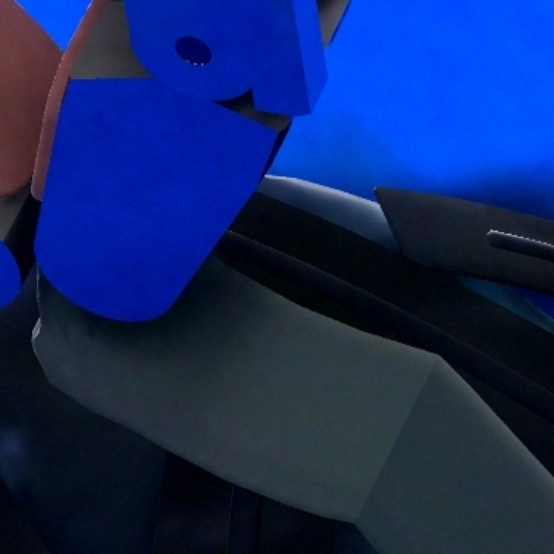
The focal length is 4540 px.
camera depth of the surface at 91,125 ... 0.594 metres.
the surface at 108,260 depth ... 0.614 metres.
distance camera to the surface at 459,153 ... 0.910 metres.
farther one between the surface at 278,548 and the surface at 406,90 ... The surface at 406,90.
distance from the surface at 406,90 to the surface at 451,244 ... 0.069 metres.
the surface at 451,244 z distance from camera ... 0.846 metres.
